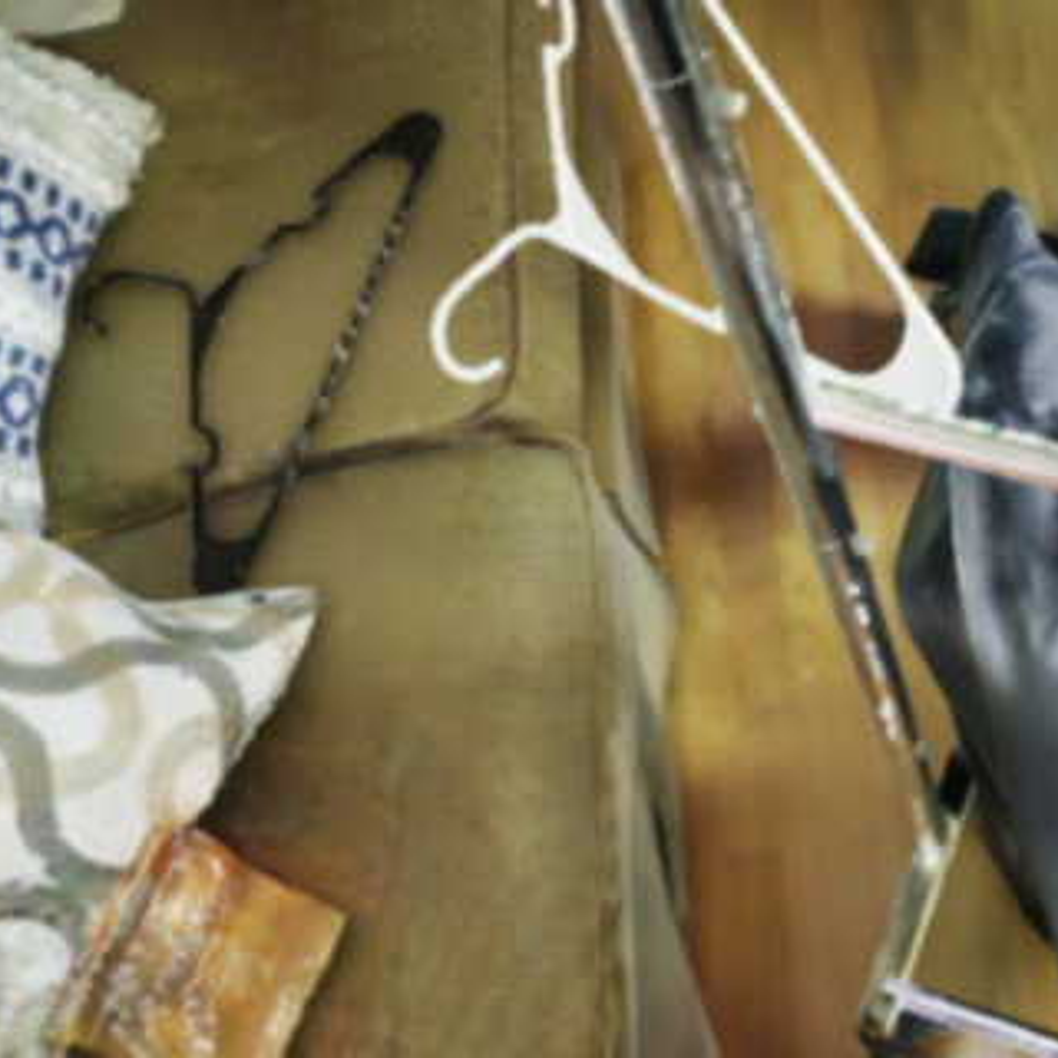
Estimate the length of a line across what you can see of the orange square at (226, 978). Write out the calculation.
Real size ≈ 12.0 cm
Edges: (119, 926), (300, 1014)
Size in pixels = √((300 − 119)² + (1014 − 926)²) = 201 px
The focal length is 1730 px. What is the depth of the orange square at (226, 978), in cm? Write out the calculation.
Distance from the camera = focal length × real size ÷ size in pixels = 1730 × 12.0 ÷ 201 = 103.3 cm
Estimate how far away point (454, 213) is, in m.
1.31
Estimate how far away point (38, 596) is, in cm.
107.0
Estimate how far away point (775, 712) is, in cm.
160.9
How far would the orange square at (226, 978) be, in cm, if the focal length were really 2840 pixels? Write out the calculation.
Distance from the camera = focal length × real size ÷ size in pixels = 2840 × 12.0 ÷ 201 = 169.6 cm
